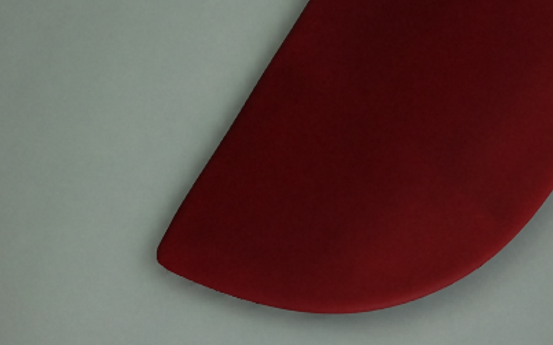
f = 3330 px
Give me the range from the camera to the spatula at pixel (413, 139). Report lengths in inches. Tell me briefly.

Estimated at 23.6 inches.

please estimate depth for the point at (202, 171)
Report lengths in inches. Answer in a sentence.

It's 23.8 inches away.

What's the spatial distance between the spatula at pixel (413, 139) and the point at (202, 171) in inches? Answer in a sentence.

They're about 1.5 inches apart.

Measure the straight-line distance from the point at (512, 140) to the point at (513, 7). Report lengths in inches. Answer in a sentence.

I get 1.2 inches.

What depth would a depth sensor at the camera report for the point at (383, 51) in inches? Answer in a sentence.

That's 24.2 inches.

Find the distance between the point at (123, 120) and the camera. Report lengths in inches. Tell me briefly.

Roughly 24.3 inches.

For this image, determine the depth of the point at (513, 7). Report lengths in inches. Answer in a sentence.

The depth is 24.2 inches.

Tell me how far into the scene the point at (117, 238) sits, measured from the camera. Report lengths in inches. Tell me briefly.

Roughly 23.6 inches.

